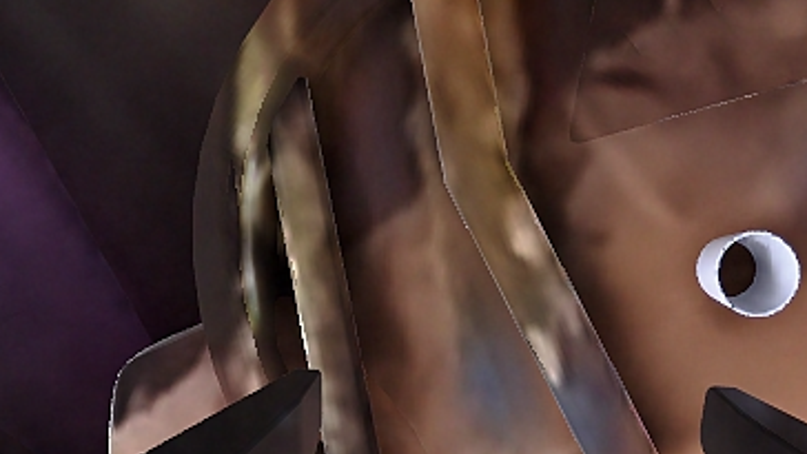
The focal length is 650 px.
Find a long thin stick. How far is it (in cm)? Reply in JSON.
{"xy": [331, 295], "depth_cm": 17.3}
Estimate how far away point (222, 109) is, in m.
0.17
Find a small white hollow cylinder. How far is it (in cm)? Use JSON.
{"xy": [774, 266], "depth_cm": 17.4}
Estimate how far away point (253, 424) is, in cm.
8.1
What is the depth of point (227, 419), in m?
0.08
